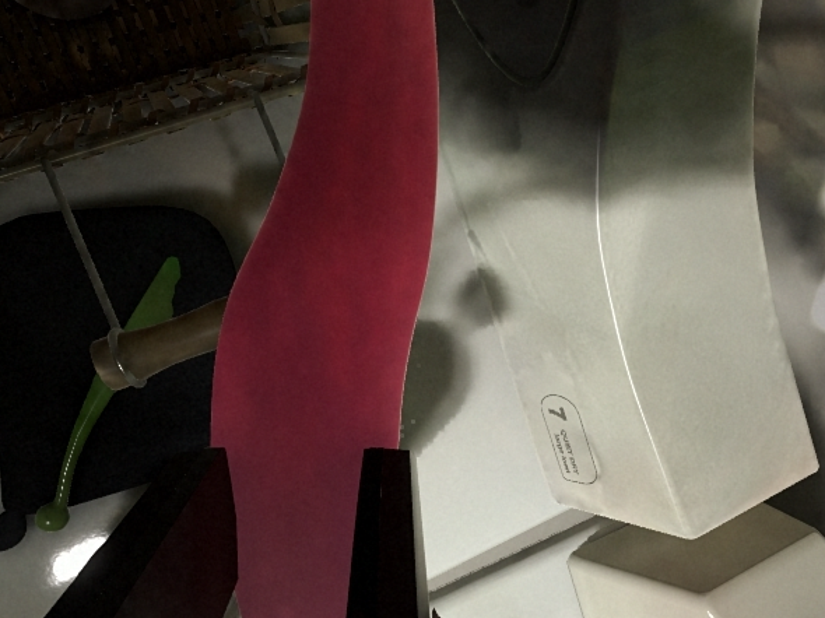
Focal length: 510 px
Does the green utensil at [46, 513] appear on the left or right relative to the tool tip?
Pretty sure it's left.
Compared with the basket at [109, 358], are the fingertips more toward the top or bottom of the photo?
The fingertips are nearer the bottom of the photo than the basket at [109, 358].
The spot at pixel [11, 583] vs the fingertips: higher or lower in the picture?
The spot at pixel [11, 583] is lower in the picture.
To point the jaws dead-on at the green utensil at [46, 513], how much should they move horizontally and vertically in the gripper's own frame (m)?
Go 0.169 meters to the left and 0.126 meters down.
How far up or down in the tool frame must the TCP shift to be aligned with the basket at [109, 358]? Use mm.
The up/down offset of the basket at [109, 358] from the tool axis, in gripper coordinates, is 15 millimeters down.
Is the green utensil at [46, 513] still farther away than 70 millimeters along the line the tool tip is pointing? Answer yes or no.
yes
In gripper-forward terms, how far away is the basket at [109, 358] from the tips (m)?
About 0.098 meters along the axis.
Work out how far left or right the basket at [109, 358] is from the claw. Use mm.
Around 82 millimeters to the left.
